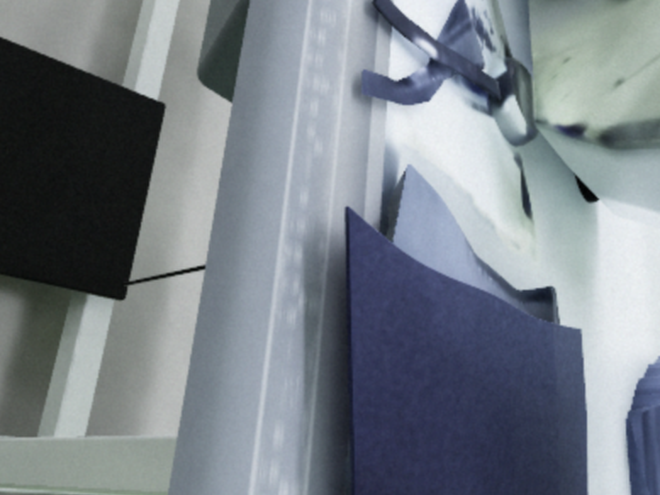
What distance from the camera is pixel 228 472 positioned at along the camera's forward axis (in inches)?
7.11

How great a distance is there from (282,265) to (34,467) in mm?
621

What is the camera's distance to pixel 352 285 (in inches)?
7.71

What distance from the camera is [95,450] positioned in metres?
0.659

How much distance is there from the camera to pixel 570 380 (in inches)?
11.71

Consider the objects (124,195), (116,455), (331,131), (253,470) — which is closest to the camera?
(253,470)

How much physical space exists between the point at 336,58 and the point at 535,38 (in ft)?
0.537

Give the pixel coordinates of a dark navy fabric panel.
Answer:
(489, 429)

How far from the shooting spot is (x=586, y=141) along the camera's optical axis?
0.313m

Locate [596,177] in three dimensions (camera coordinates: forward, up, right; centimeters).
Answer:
(35.6, 3.8, 14.6)

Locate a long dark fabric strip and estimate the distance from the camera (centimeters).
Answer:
(445, 56), 27.0 centimeters

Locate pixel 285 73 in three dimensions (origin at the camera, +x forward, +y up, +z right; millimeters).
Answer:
(222, 57, -14)

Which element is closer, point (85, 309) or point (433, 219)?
point (433, 219)

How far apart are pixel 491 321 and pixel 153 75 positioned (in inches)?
35.21

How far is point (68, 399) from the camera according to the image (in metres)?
0.859

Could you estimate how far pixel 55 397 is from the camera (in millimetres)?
866

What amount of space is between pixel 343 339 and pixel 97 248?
765 millimetres

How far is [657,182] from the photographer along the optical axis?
12.79 inches

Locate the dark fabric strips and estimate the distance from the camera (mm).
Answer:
(409, 94), 251 mm

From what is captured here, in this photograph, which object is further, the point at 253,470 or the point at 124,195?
the point at 124,195
